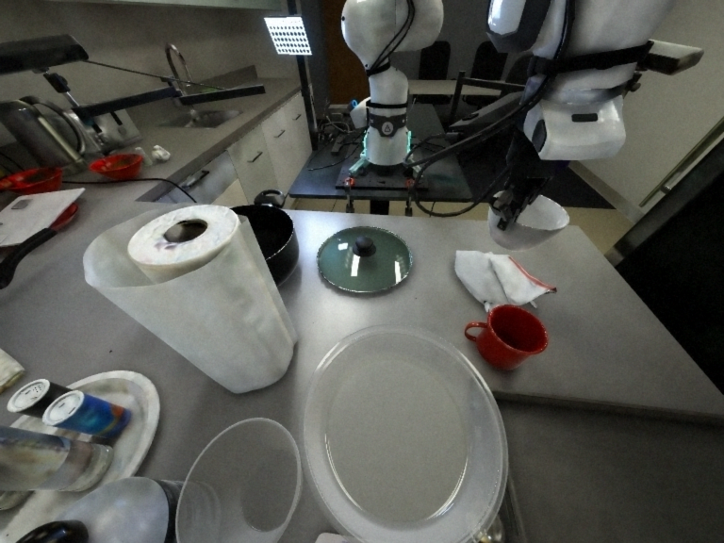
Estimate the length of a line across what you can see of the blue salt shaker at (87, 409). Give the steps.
True span: about 5.0 cm
Opposite edges: (83, 433), (91, 395)
Apparent span = sqrt((91 - 83)^2 + (433 - 395)^2) = 39 px
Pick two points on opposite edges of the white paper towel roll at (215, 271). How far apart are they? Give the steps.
True span: about 15.6 cm
Opposite edges: (163, 340), (251, 226)
Apparent span = sqrt((251 - 163)^2 + (340 - 226)^2) = 144 px
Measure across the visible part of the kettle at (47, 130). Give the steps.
True span: about 19.8 cm
Opposite edges: (26, 150), (67, 114)
Apparent span = sqrt((67 - 26)^2 + (150 - 114)^2) = 55 px
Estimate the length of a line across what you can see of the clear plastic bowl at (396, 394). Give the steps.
True span: about 25.7 cm
Opposite edges: (299, 433), (505, 433)
Apparent span = 505 - 299 = 206 px
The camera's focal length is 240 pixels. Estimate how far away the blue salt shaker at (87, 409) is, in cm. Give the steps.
Distance from the camera = focal length * true span / apparent span = 240 * 5.0 / 39 = 30.8 cm
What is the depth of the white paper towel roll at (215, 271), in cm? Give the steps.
Distance from the camera = focal length * true span / apparent span = 240 * 15.6 / 144 = 26.0 cm
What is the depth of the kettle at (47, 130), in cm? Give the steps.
Distance from the camera = focal length * true span / apparent span = 240 * 19.8 / 55 = 86.4 cm
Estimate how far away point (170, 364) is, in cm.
43.6
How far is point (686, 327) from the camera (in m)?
0.502
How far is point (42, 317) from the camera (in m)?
0.508
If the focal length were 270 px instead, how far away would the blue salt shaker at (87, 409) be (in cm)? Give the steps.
Distance from the camera = focal length * true span / apparent span = 270 * 5.0 / 39 = 34.6 cm
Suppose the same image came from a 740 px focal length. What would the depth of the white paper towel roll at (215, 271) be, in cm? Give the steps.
Distance from the camera = focal length * true span / apparent span = 740 * 15.6 / 144 = 80.2 cm
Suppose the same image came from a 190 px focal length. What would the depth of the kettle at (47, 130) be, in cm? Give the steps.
Distance from the camera = focal length * true span / apparent span = 190 * 19.8 / 55 = 68.4 cm
